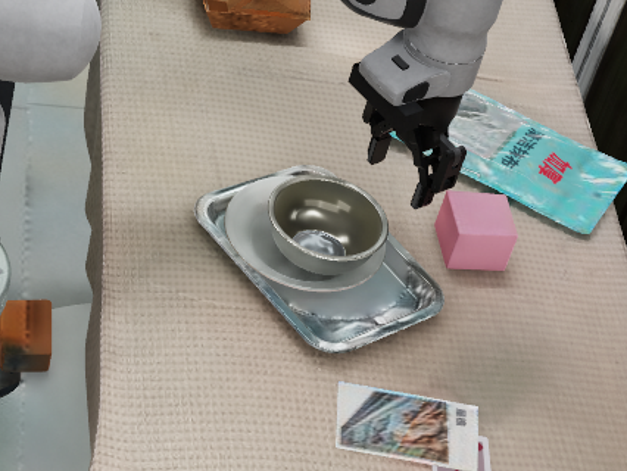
Input: What's the actual width of the small steel bowl? (in centimeters) A rough figure will do.
Output: about 13 centimeters
